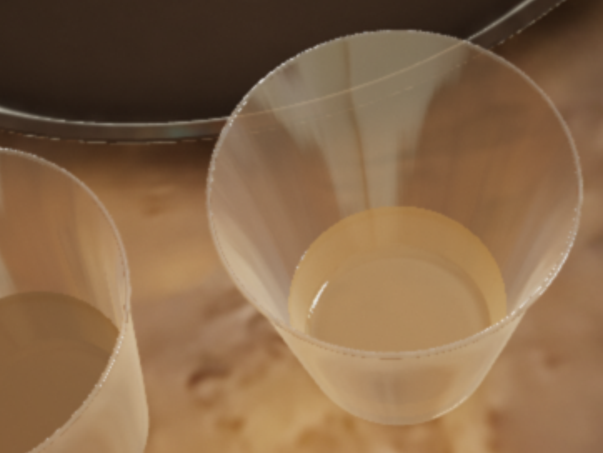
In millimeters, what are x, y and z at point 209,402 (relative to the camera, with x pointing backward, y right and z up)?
(-323, -25, -47)

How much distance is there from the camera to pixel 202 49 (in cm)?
37.3

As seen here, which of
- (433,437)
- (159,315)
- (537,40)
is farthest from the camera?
(537,40)

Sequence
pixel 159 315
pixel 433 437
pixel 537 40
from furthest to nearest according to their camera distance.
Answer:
pixel 537 40 > pixel 159 315 > pixel 433 437

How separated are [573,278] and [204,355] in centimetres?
10.2

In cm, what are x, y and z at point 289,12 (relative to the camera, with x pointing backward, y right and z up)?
(-37.7, -0.4, 6.6)

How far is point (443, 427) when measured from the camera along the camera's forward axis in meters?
0.314

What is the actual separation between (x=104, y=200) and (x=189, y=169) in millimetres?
27

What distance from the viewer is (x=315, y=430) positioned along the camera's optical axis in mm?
317

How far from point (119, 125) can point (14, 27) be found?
71mm

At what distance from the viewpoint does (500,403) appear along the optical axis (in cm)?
31.6

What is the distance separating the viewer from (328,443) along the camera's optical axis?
12.40 inches

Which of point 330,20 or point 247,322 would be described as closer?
point 247,322

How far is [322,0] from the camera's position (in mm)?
377

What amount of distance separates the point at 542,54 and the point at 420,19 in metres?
0.038

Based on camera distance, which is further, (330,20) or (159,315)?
(330,20)

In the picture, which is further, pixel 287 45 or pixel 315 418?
pixel 287 45

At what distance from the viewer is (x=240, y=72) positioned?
0.368 m

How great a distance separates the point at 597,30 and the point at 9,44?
0.593ft

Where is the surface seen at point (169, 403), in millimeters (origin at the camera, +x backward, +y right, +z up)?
(-324, -36, -48)

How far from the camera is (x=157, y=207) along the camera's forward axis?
13.87 inches

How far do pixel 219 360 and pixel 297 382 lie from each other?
0.074 ft

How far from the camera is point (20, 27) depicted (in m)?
0.384
